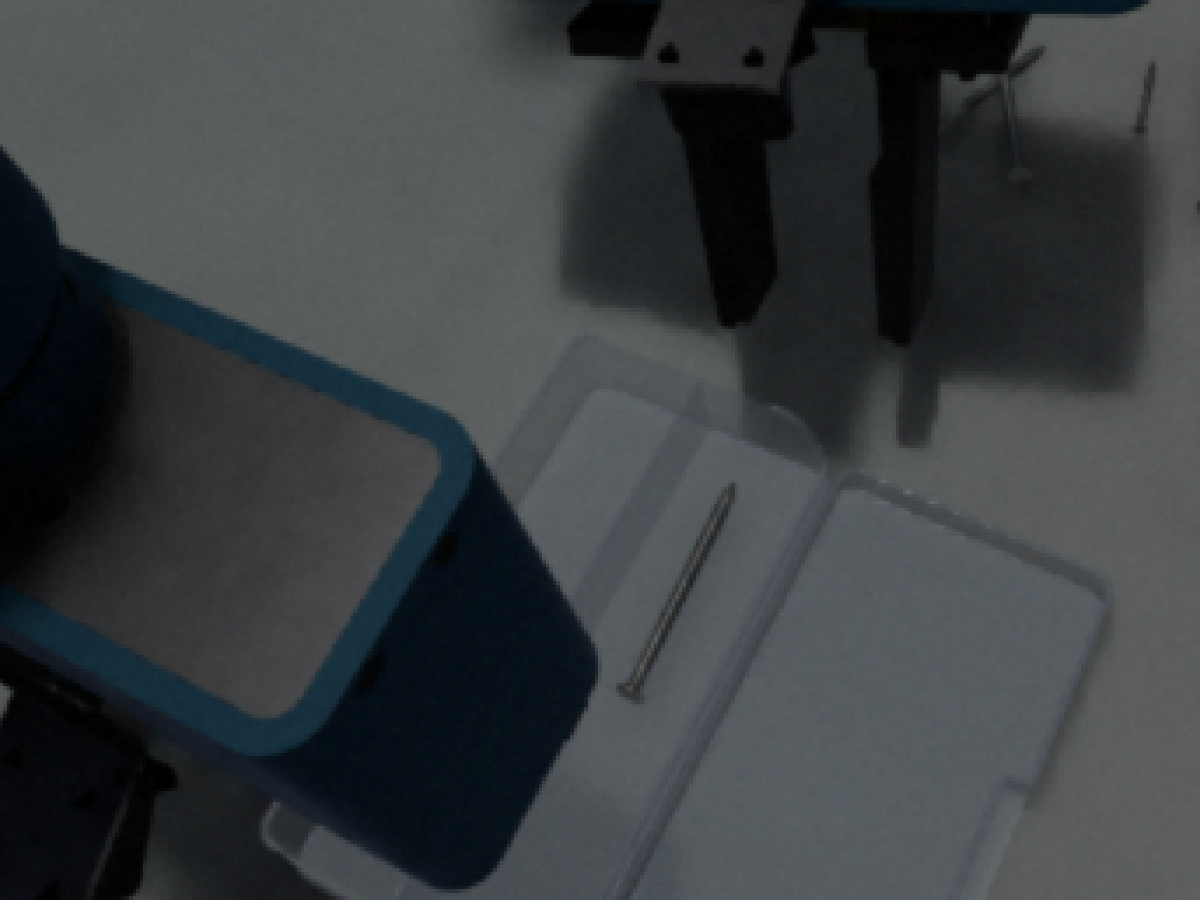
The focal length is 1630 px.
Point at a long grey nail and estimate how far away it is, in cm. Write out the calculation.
Position in the image: (673, 604)
Edges: (627, 699), (721, 494)
Apparent size = sqrt((721 - 627)**2 + (699 - 494)**2) = 226 px
Physical size ~ 5.5 cm
Distance = focal length * physical size / apparent size = 1630 * 5.5 / 226 = 39.7 cm
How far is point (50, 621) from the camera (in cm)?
19.7
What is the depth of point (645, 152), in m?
0.455
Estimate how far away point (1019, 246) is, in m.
0.426
